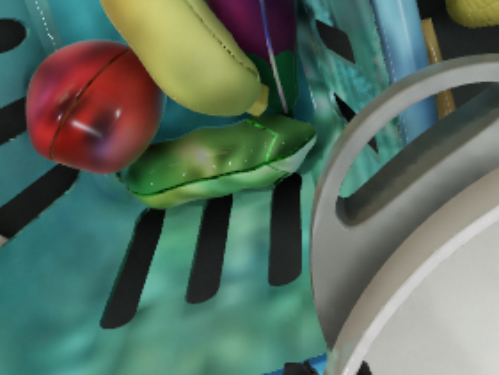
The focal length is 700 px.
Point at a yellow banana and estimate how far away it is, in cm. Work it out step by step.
Position in the image: (155, 22)
Edges: (136, 55), (211, 9)
Size in pixels = sqrt((211 - 136)^2 + (55 - 9)^2) = 88 px
Actual size: about 3.3 cm
Depth = focal length * actual size / size in pixels = 700 * 3.3 / 88 = 26.2 cm
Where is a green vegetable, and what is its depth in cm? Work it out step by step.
Position in the image: (194, 192)
Edges: (145, 204), (305, 156)
Size in pixels = sqrt((305 - 145)^2 + (204 - 156)^2) = 167 px
Actual size: about 7.1 cm
Depth = focal length * actual size / size in pixels = 700 * 7.1 / 167 = 29.8 cm
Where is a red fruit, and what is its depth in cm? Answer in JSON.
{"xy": [89, 141], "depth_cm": 26.1}
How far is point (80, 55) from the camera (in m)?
0.26
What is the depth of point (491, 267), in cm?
15.4
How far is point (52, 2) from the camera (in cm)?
30.1
